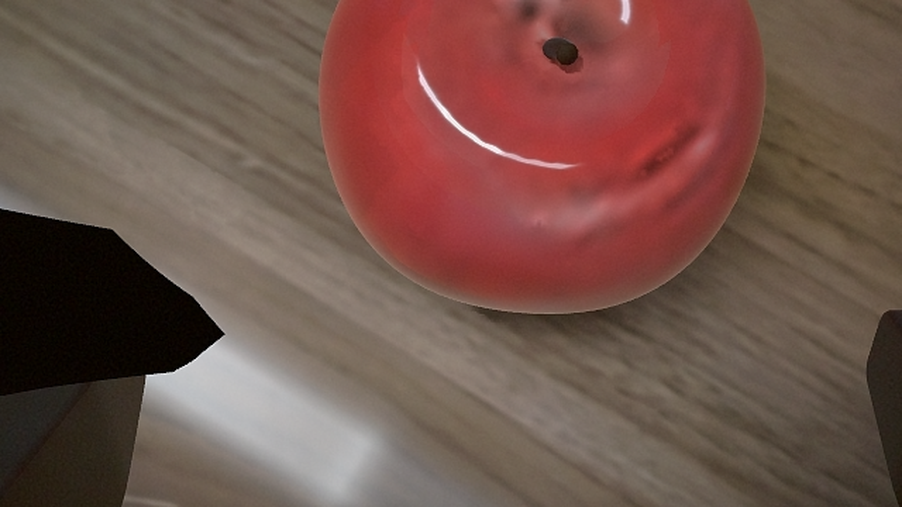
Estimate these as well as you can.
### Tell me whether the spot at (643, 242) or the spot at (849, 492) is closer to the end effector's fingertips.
the spot at (643, 242)

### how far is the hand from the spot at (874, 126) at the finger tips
approximately 5.0 inches

